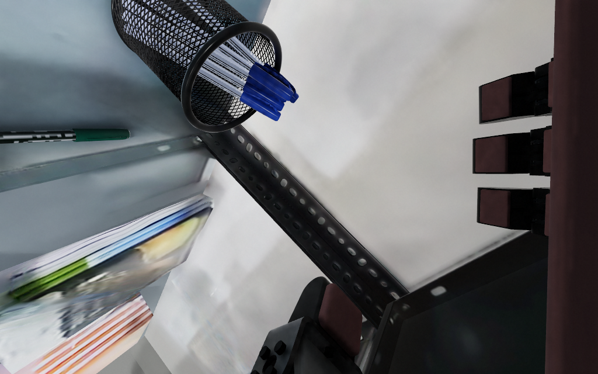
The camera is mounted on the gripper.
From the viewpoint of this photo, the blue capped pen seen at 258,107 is 0.227 m away.
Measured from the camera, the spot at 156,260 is 0.424 m away.
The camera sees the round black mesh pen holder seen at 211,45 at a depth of 0.151 m.
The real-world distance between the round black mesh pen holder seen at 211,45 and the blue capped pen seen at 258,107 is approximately 0.079 m.
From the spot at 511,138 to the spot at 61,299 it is 0.474 m.
